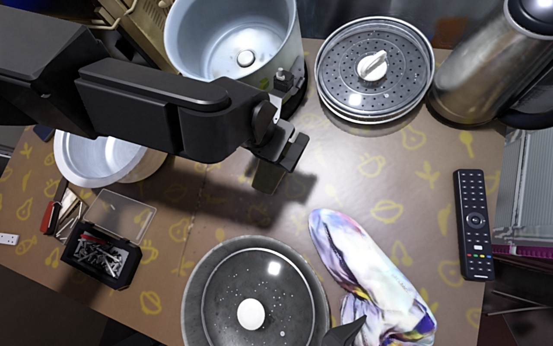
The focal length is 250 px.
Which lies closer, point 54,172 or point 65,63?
point 65,63

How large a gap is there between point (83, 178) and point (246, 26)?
49.3 centimetres

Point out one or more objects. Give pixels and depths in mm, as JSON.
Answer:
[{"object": "black remote control", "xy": [471, 208], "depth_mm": 456}, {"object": "black tool box", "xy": [103, 208], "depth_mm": 640}, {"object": "lid", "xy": [360, 67], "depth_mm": 502}]

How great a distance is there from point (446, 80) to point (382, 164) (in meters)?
0.19

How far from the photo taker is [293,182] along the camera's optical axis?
0.56m

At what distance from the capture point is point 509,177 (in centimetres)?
76.9

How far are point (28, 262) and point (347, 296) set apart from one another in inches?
31.52

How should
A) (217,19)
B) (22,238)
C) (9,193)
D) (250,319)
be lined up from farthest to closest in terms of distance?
(9,193) > (22,238) > (217,19) > (250,319)

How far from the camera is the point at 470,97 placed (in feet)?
1.40

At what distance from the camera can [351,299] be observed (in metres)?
0.45

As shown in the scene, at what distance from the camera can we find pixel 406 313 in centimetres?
38.1

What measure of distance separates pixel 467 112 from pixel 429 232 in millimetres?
233

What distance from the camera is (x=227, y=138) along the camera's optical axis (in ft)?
0.87

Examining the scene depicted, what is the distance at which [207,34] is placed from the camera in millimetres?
564

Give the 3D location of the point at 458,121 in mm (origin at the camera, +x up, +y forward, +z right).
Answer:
(100, 490, 356)

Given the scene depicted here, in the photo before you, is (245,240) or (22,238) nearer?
(245,240)

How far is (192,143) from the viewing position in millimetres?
259

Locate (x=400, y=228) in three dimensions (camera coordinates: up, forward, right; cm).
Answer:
(-10.9, 49.3, 24.4)
